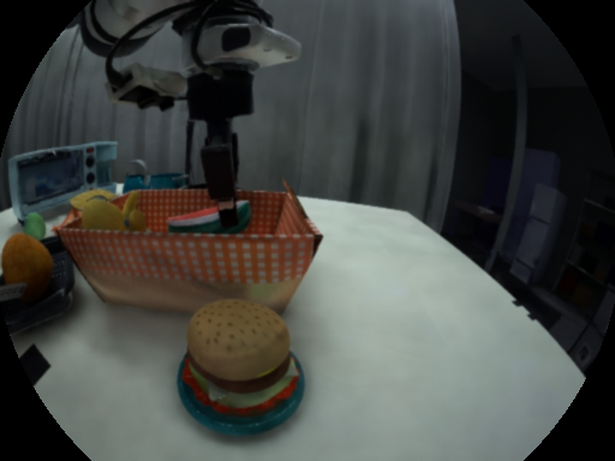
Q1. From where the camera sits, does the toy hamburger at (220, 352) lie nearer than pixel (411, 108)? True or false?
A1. true

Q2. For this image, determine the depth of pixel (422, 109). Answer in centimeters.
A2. 77

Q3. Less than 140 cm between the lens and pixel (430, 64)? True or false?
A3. true

